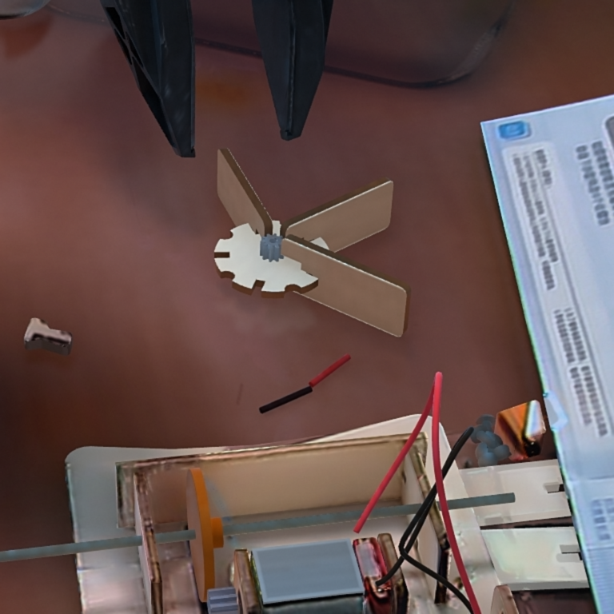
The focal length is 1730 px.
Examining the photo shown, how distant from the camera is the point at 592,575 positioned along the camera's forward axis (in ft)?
1.135

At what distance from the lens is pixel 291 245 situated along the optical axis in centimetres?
41.5

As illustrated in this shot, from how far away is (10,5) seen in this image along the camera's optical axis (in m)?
0.511

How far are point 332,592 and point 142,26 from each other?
0.150 metres

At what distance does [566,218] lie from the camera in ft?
1.439

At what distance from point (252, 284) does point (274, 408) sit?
37 millimetres

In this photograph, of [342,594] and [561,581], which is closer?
[342,594]

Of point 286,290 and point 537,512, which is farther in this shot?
point 286,290

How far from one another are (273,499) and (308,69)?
115 millimetres

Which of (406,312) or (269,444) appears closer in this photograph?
(269,444)

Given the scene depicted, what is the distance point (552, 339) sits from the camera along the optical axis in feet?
1.320

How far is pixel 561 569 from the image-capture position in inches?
13.90

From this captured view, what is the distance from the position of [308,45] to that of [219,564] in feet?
0.440

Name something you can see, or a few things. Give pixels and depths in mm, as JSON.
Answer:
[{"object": "small scrap", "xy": [44, 340], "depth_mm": 401}, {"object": "orange small block", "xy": [510, 424], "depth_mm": 380}, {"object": "partly assembled paddle wheel", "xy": [252, 260], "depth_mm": 420}]

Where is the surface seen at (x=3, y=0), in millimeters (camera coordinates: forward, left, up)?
(509, 89, 90)

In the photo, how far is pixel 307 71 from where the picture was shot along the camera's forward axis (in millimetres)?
419

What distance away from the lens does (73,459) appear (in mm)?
369

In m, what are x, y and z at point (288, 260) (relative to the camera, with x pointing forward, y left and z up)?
(0.421, 0.005, 0.011)
